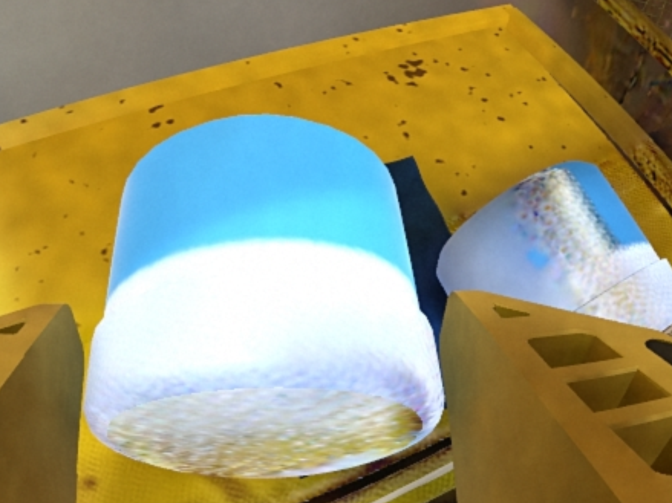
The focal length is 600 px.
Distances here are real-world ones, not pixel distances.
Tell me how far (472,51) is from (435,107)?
0.160 feet

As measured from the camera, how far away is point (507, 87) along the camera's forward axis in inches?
10.26

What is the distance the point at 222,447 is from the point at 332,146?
0.053 meters

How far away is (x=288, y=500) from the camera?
0.516ft

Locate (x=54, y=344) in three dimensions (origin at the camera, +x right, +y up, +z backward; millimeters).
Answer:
(-41, -15, -82)

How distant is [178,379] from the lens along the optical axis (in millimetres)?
73

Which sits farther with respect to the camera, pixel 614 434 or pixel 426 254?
pixel 426 254

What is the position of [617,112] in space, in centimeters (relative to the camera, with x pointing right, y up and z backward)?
(13.2, 6.0, -25.4)

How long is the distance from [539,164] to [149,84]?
6.41 inches

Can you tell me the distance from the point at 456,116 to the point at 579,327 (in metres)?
0.180

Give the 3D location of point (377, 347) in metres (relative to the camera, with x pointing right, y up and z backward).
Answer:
(0.006, -0.013, -0.079)

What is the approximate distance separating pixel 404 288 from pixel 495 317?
1.6cm

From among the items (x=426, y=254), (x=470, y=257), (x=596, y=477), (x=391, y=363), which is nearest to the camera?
(x=596, y=477)

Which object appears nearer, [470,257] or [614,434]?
[614,434]

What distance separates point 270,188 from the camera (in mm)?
89

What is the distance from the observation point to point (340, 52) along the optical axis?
25.3cm

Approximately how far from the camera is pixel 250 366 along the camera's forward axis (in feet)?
0.237

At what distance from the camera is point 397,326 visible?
84 millimetres

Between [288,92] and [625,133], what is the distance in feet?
0.502

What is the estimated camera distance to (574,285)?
0.133 meters

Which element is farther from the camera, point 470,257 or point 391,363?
point 470,257

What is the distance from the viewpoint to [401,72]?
257 millimetres

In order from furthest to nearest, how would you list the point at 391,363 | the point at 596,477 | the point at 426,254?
the point at 426,254, the point at 391,363, the point at 596,477
